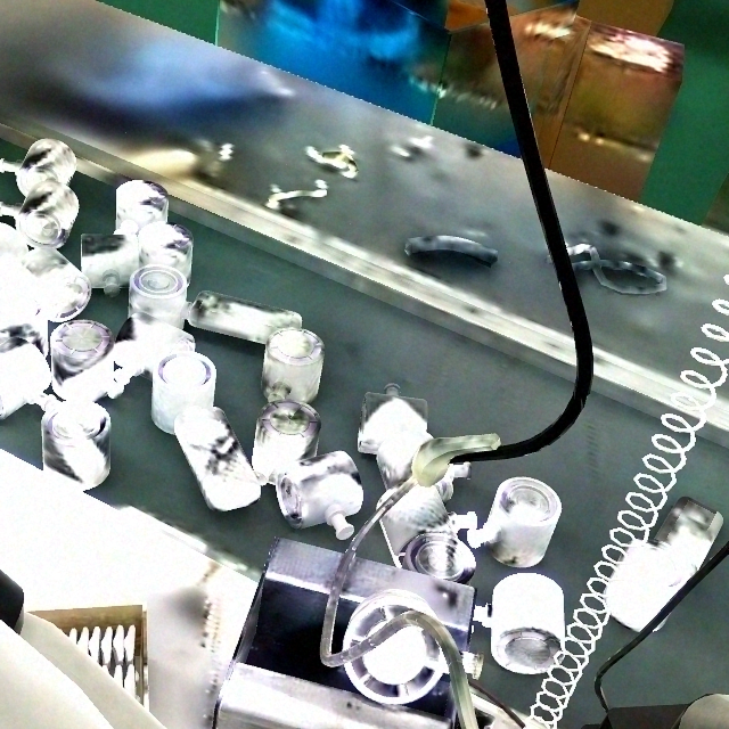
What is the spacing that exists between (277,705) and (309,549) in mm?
109

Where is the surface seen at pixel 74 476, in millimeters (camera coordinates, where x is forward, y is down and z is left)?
(856, 89, 229)

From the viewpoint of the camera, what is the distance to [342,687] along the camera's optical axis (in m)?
0.65

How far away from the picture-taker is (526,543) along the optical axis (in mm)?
859

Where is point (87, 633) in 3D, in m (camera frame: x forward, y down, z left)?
(0.693, 0.172, 0.177)

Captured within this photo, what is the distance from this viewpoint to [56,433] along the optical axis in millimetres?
845

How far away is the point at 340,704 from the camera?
1.888 ft

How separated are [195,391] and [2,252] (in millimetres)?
266

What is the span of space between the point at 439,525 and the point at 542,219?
0.38 meters

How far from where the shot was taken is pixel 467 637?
2.045 feet

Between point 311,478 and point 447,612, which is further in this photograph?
point 311,478

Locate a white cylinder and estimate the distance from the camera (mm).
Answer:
[219,486], 840 mm

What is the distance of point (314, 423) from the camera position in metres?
0.90

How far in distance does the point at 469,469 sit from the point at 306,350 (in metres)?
0.18

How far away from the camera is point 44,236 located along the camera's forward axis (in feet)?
3.61

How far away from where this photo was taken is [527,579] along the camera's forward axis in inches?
31.61

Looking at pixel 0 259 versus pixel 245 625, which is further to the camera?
pixel 0 259

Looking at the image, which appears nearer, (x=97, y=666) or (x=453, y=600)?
(x=97, y=666)

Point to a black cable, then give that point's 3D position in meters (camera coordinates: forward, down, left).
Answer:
(573,406), at (0.559, 0.021, -0.108)
